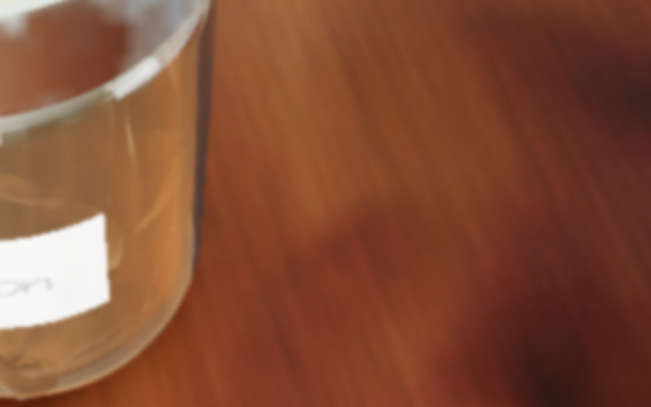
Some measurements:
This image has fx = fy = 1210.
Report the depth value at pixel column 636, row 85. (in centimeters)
Approximately 30.2 cm.

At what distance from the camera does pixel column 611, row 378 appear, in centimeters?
Approximately 25.7 cm.

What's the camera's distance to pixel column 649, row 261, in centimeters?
Approximately 27.5 cm.

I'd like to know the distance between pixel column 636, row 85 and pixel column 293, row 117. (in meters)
Approximately 0.084 m.

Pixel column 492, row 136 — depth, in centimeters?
Approximately 28.8 cm.

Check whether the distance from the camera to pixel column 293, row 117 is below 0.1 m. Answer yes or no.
No.

